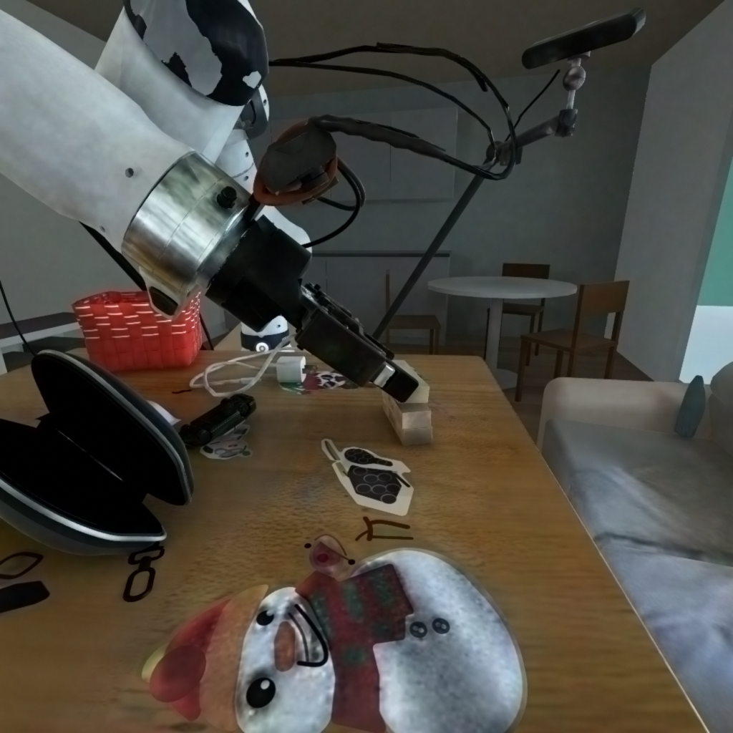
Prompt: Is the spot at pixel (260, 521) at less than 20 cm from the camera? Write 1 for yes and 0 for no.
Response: 0

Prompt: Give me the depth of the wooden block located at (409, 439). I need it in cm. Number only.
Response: 33

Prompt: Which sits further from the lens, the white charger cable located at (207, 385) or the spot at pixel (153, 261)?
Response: white charger cable located at (207, 385)

